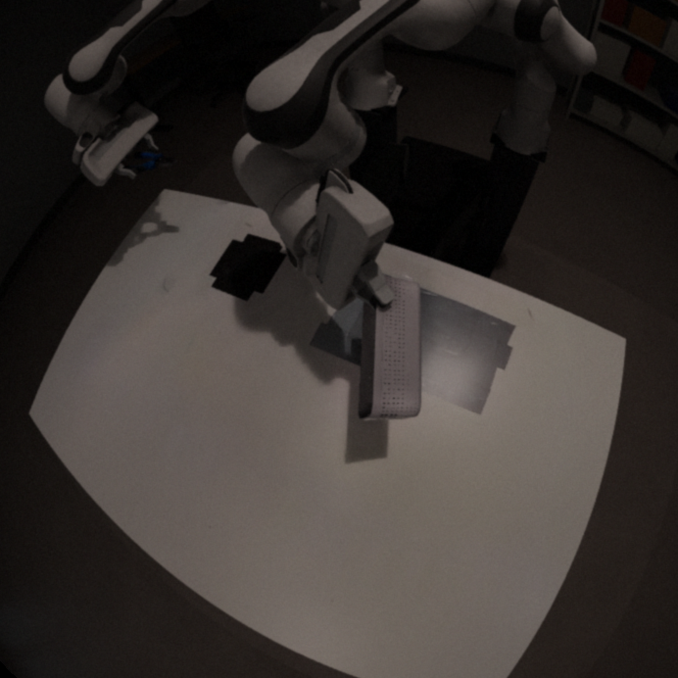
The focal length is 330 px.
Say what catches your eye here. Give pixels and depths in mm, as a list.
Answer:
- grey container (404, 312): 372 mm

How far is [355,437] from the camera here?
1.596 ft

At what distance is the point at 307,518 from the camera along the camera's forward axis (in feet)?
1.47

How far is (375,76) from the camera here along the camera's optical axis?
0.77m

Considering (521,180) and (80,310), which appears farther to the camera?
(521,180)

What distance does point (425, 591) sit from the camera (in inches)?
15.05

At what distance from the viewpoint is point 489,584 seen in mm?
369

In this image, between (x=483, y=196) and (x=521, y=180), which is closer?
(x=521, y=180)

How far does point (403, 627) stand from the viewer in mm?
362

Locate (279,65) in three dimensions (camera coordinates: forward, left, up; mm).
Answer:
(243, 61, 266)

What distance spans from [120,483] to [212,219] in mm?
600

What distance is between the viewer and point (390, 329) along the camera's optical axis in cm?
36.3

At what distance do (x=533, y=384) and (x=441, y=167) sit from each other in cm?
96.7

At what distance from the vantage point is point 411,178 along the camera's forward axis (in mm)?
1095

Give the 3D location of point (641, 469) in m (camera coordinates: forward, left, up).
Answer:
(0.938, -1.308, -0.587)

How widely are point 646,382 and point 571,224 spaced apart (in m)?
0.92

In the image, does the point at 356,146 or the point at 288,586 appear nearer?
the point at 356,146

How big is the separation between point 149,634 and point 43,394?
4.267ft
